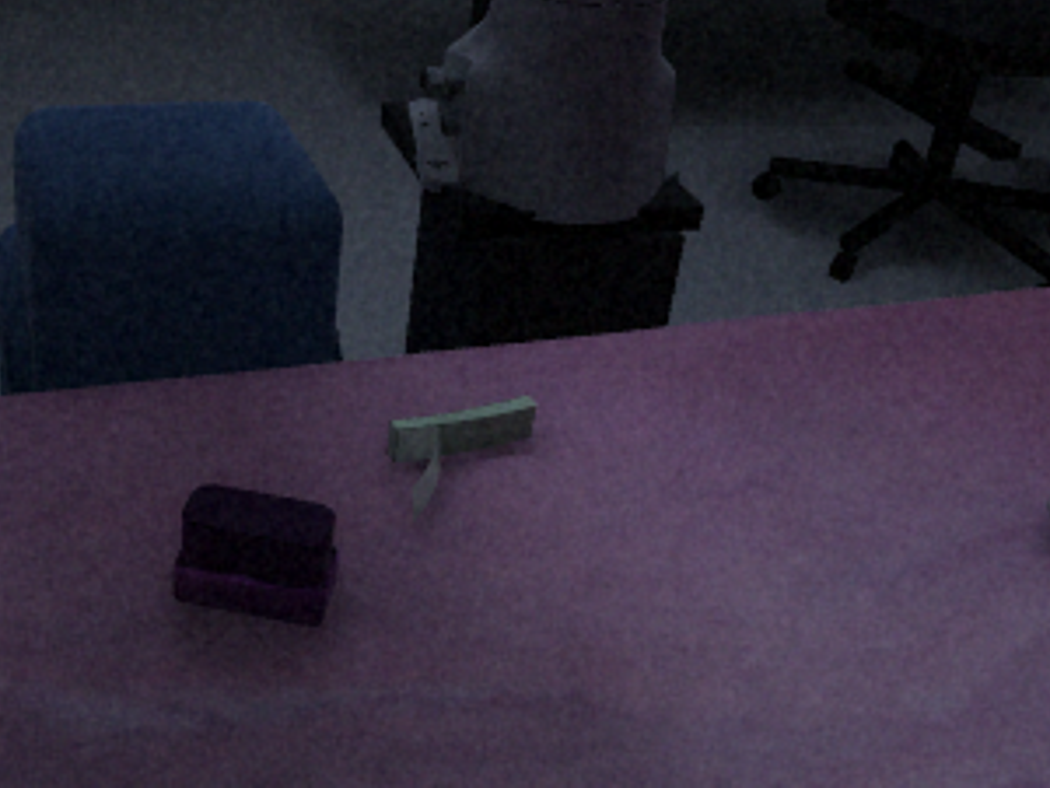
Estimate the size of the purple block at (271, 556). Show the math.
True size ≈ 6.2 cm
Endpoints: (182, 540), (335, 568)
Size in pixels = √((335 − 182)² + (568 − 540)²) = 156 px
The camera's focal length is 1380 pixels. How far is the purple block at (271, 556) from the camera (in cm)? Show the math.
Distance from the camera = focal length × true size / size in pixels = 1380 × 6.2 / 156 = 54.8 cm
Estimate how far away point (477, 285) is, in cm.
90.2
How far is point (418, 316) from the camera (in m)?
1.038
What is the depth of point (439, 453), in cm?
66.4
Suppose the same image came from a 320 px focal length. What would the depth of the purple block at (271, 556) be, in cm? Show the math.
Distance from the camera = focal length × true size / size in pixels = 320 × 6.2 / 156 = 12.7 cm
